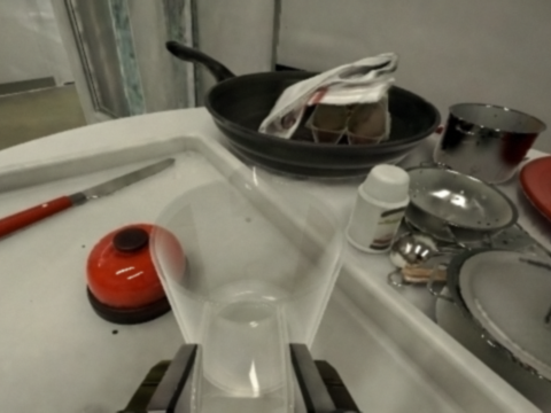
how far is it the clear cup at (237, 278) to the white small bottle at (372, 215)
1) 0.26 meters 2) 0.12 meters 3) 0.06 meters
2)
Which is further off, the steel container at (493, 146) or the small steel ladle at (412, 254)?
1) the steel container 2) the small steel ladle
1)
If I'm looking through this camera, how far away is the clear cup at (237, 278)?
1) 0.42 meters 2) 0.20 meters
2)
